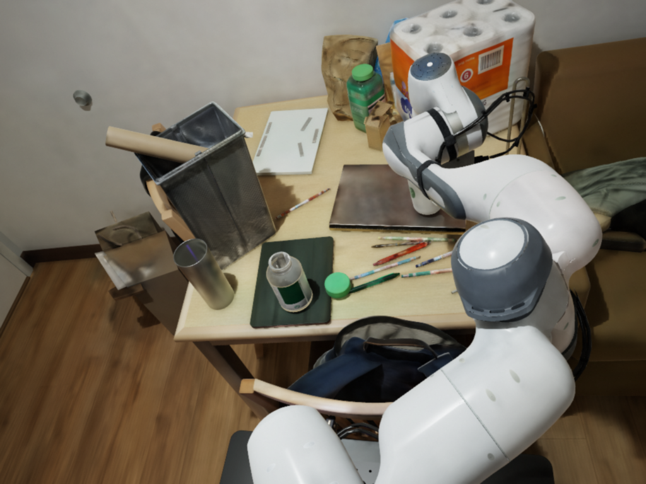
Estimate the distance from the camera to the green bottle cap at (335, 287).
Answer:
1157 mm
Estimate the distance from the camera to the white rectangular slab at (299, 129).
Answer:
1589 mm
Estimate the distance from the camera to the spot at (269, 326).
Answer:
1155 mm
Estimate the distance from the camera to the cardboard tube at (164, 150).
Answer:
1077 mm
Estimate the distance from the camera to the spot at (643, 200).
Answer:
1412 mm
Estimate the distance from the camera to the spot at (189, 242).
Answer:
1133 mm
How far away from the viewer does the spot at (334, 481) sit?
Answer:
503 mm
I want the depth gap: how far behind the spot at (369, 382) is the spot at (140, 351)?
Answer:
1080 mm
